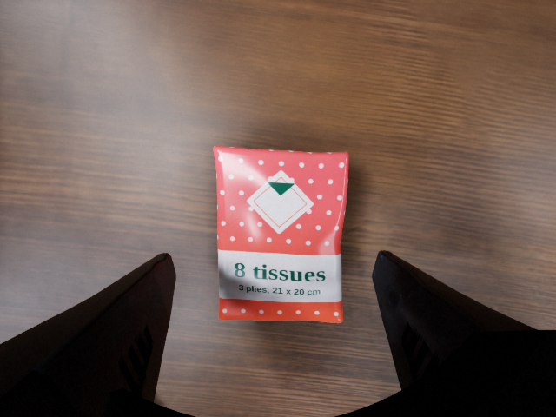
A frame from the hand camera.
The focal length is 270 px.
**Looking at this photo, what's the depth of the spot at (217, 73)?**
4.9 inches

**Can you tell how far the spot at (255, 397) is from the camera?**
6.3 inches

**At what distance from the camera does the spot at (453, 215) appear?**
5.5 inches

